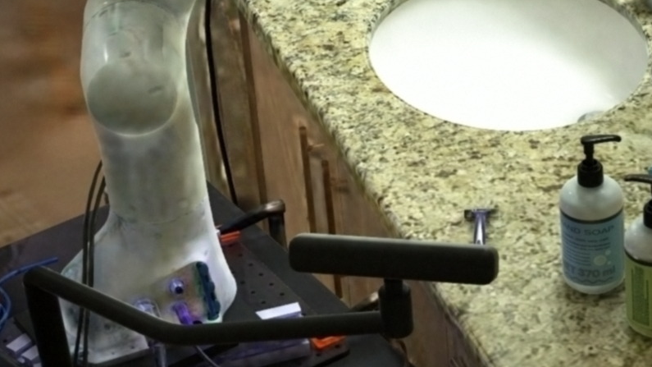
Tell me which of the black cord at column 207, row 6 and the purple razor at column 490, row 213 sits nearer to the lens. the purple razor
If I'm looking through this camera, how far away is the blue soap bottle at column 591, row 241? 2.35 metres
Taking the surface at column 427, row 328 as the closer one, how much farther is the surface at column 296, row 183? 0.49 metres
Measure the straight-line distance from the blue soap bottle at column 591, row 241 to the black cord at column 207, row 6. 0.95 metres
